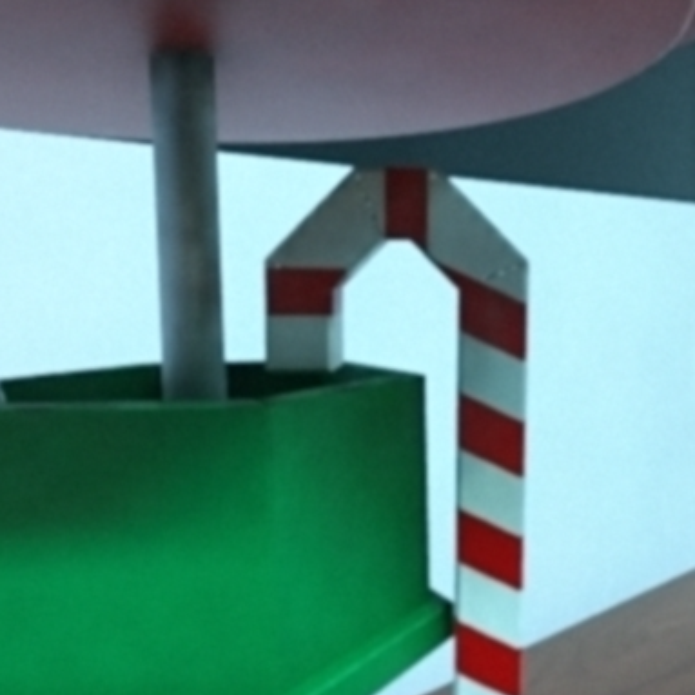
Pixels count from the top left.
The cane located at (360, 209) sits 8 centimetres from the camera.
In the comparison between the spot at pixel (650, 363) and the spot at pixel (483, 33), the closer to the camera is the spot at pixel (483, 33).
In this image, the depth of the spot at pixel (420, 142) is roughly 59 centimetres.
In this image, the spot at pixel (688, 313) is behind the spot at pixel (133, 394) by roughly 72 centimetres.
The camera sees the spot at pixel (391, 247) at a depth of 58 centimetres.
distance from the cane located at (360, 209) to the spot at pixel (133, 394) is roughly 4 centimetres
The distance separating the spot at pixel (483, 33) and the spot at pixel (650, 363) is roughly 76 centimetres.
